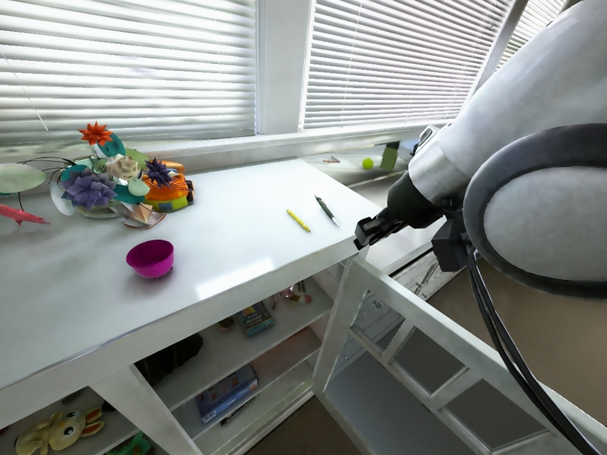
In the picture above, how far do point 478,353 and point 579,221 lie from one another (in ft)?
1.430

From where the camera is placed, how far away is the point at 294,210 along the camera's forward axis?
0.533 metres

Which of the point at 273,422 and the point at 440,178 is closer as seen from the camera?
the point at 440,178

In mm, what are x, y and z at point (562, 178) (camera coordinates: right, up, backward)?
(129, 24, -114)

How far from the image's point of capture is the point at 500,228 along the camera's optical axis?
0.138 m

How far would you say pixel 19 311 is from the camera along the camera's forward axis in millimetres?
282

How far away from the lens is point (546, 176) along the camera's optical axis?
11.9 centimetres

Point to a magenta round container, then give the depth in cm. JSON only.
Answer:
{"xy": [153, 253], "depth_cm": 36.2}

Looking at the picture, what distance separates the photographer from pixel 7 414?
238mm

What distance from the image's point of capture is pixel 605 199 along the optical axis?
10.4 cm

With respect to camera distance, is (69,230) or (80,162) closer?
(69,230)

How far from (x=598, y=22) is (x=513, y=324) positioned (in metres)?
2.133

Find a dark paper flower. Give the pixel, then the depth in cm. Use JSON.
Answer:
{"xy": [158, 169], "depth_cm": 39.0}

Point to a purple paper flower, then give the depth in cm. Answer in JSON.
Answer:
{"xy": [92, 186], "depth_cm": 32.8}

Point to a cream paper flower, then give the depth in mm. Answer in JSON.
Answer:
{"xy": [125, 166], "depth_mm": 312}

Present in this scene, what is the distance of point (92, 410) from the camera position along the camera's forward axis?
1.623 ft

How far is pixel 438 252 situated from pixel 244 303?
0.291 m

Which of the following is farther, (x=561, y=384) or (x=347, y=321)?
(x=561, y=384)

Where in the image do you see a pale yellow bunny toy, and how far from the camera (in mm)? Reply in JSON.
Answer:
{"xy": [38, 437], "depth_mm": 441}

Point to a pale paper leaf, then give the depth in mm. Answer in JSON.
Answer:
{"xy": [27, 177], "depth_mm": 348}

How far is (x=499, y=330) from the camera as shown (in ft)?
0.521

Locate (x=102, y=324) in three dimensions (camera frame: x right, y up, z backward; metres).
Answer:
(-0.245, -0.118, -0.280)

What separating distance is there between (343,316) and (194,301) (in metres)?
0.493
